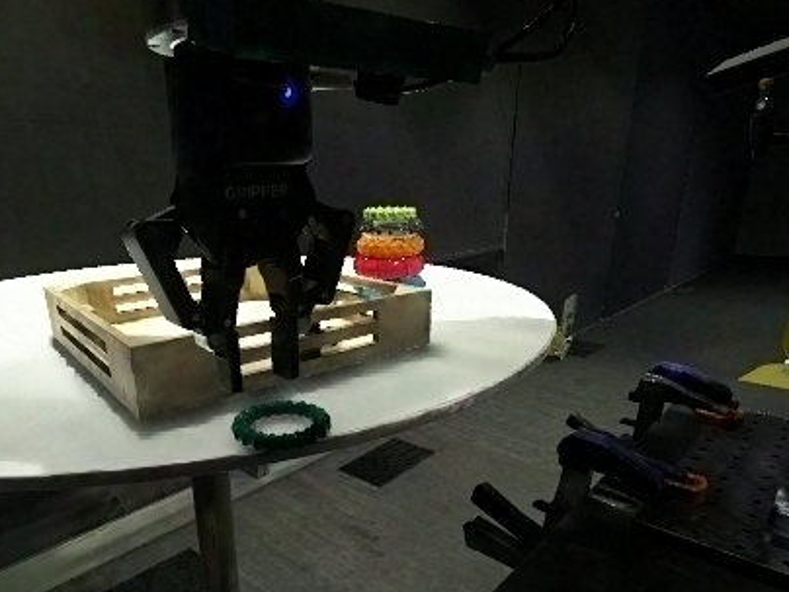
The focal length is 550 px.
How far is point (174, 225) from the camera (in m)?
0.27
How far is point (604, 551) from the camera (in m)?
0.39
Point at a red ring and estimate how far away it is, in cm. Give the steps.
Pixel: (375, 268)
Opposite edges: (353, 266), (423, 266)
Apparent size = 423 - 353 = 70 px
Real size: about 9.0 cm
Distance from the camera = focal length * real size / apparent size = 550 * 9.0 / 70 = 70.7 cm
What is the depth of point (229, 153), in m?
0.27
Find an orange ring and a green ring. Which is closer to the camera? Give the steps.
Orange ring: at (370, 247), depth: about 70.7 cm
Green ring: at (319, 424), depth: about 34.4 cm
Depths: 34.4 < 70.7
Answer: green ring
